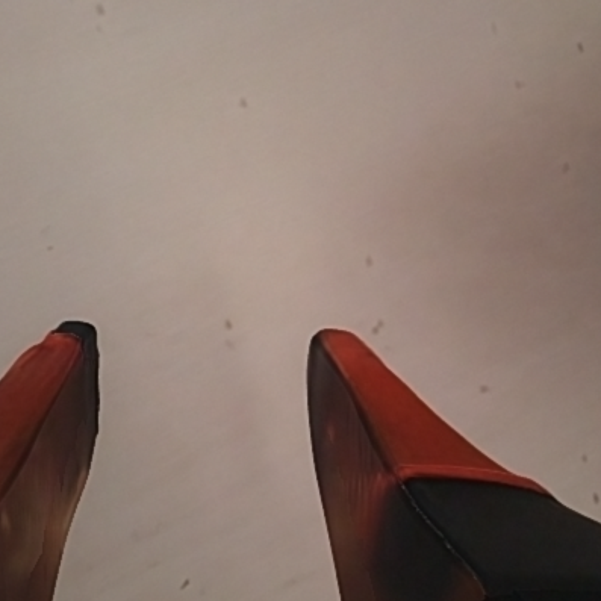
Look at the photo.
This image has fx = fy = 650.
the surface at column 264, row 70 camera range - 9 inches
the surface at column 433, row 445 z-depth - 3 inches
the surface at column 433, row 193 range from camera - 9 inches
estimated 3D distance, the surface at column 433, row 193 to the surface at column 264, row 70 - 3 inches
